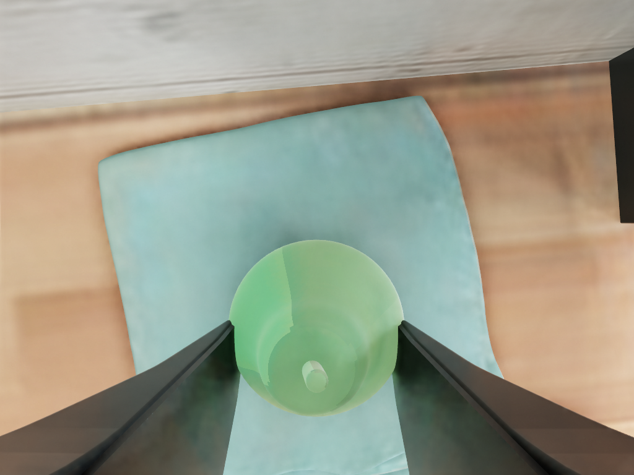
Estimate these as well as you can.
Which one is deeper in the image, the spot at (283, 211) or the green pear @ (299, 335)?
spot at (283, 211)

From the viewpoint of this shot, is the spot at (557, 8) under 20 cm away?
yes

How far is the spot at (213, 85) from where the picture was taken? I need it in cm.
13.9

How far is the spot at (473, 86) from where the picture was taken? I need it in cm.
14.9

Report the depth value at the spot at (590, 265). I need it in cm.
15.1

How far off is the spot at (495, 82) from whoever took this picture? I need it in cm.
14.9

